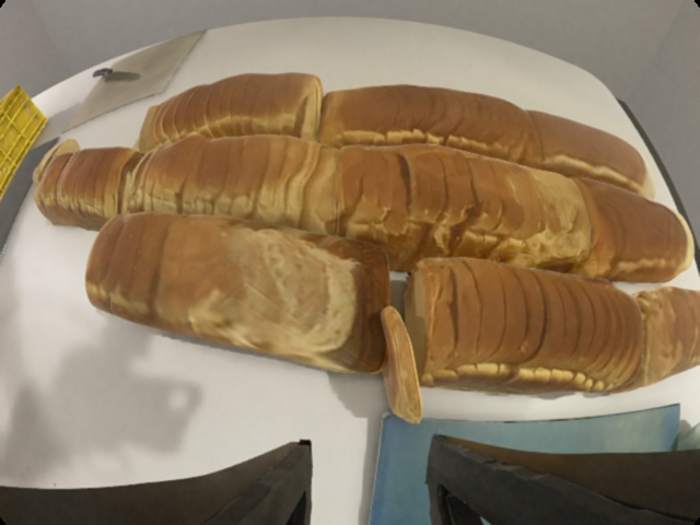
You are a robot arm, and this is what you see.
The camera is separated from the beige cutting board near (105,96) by 0.513 metres.
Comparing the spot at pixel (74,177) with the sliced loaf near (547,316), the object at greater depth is the spot at pixel (74,177).
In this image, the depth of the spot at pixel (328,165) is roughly 0.274 metres.
